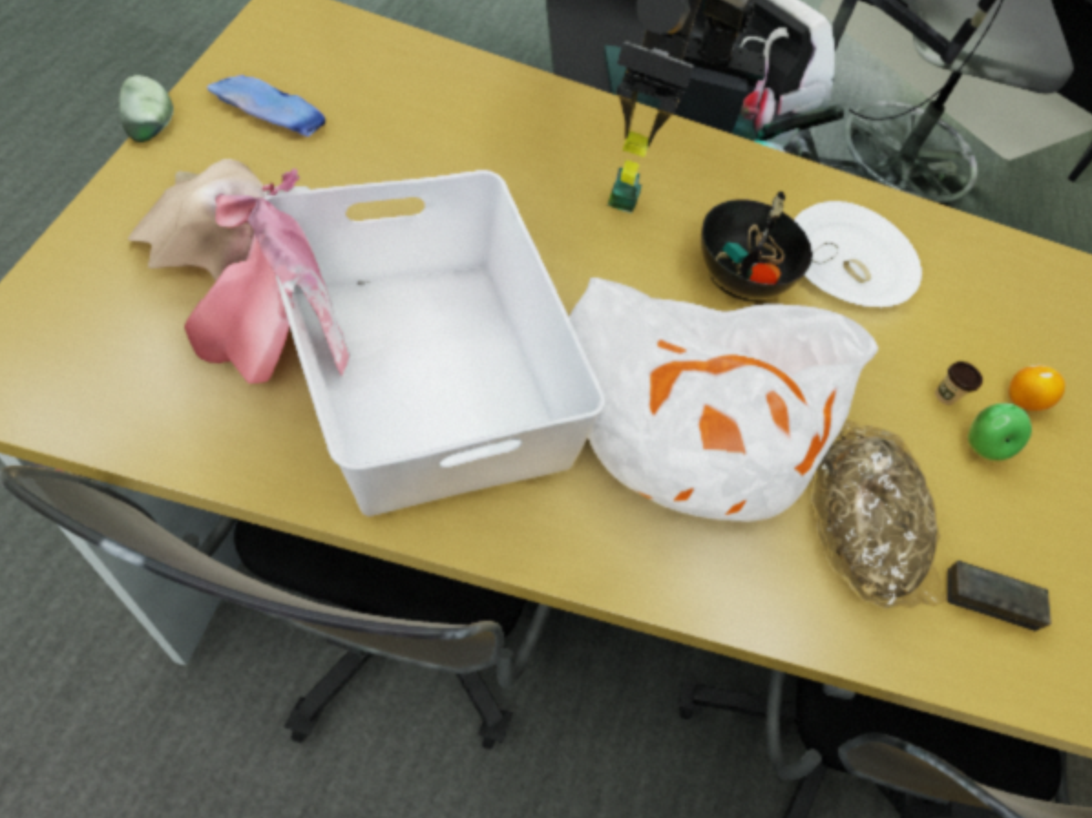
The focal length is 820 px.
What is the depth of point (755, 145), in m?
1.44
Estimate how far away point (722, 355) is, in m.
0.98
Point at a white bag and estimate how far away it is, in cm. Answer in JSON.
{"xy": [758, 386], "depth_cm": 96.9}
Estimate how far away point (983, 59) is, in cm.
215.7
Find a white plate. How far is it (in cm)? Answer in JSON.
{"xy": [871, 243], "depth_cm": 137.0}
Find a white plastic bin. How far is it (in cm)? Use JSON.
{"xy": [459, 400], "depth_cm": 103.8}
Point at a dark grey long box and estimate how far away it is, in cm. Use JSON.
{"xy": [983, 596], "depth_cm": 103.3}
